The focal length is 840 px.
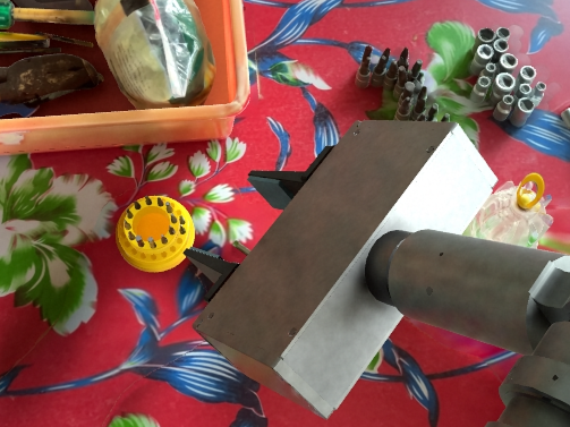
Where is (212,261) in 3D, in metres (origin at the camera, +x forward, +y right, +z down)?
(0.487, -0.042, 0.028)

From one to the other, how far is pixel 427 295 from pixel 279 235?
0.116 meters

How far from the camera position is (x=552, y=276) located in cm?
31.0

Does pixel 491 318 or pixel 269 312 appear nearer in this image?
pixel 491 318

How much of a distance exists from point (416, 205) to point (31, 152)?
331 mm

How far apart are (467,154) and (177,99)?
0.230 meters

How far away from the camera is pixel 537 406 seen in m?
0.266

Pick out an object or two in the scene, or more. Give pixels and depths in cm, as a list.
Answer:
- green handled screwdriver (2, 14): 62.7 cm
- yellow bit holder (139, 227): 58.9 cm
- steel socket (482, 61): 62.8 cm
- rusty pliers (56, 68): 61.4 cm

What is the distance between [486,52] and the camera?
2.077 ft

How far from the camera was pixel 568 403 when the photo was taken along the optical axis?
255mm

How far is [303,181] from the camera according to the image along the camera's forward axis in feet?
1.583

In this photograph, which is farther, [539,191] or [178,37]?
[178,37]

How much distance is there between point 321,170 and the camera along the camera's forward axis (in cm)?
46.5

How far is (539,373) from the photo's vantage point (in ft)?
0.876

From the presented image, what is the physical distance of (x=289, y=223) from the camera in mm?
447

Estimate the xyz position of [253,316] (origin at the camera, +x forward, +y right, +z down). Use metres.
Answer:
(0.407, -0.015, 0.050)

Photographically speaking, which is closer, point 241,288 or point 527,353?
point 527,353

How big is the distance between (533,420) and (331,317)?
0.135 m
